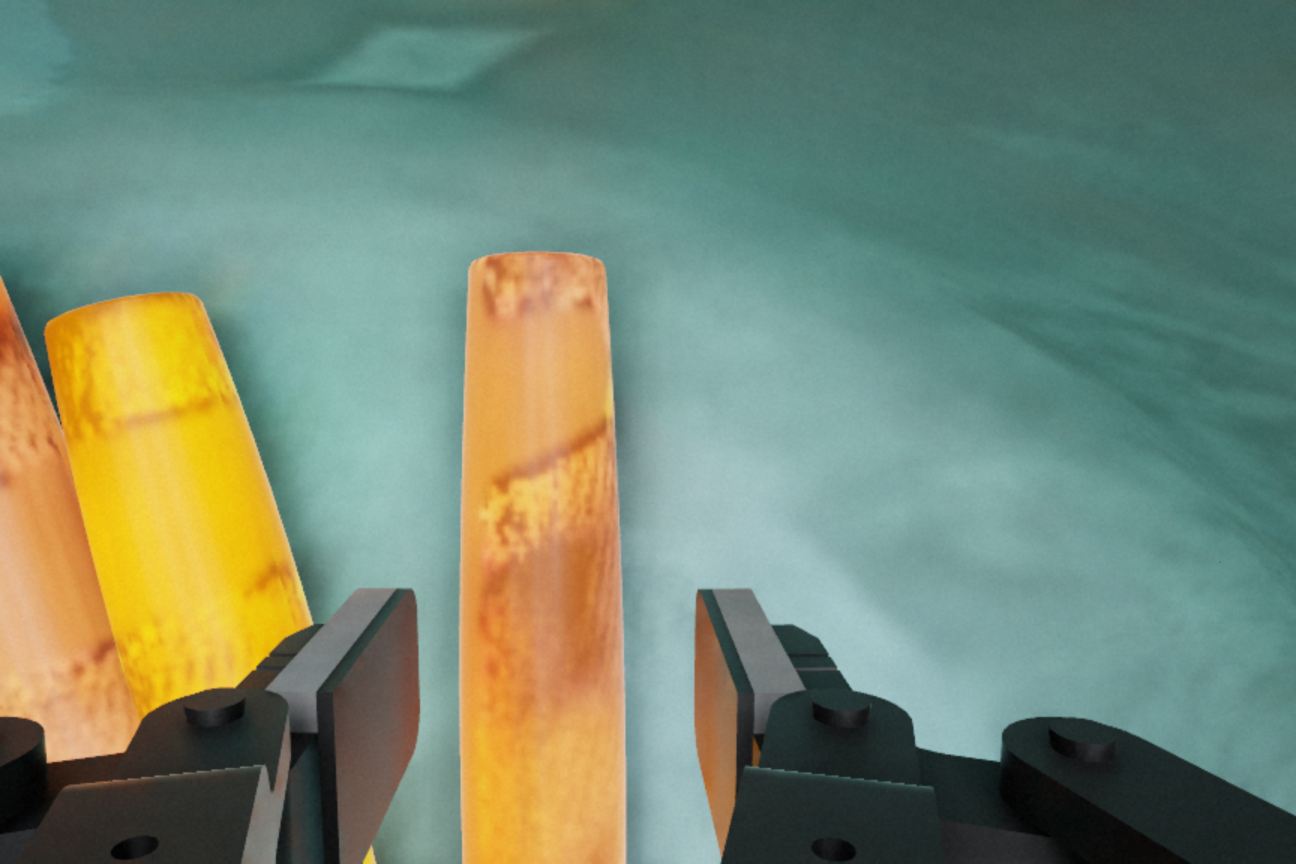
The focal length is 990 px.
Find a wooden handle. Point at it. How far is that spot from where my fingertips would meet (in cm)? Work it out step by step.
Where the fingertips would meet: at (553, 677), depth ≈ 12.5 cm
Wooden handle: at (548, 764), depth ≈ 15.4 cm
Ahead = object depth - fingertip depth = 15.4 - 12.5 = 2.9 cm
Right of the fingertips ≈ -0.2 cm
Down from the fingertips ≈ 2.0 cm
Distance = √(ahead² + right² + down²) = √(2.9² + (-0.2)² + 2.0²) = 3.5 cm
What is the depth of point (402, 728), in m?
0.12
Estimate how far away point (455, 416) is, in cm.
18.0
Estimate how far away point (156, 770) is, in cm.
7.6
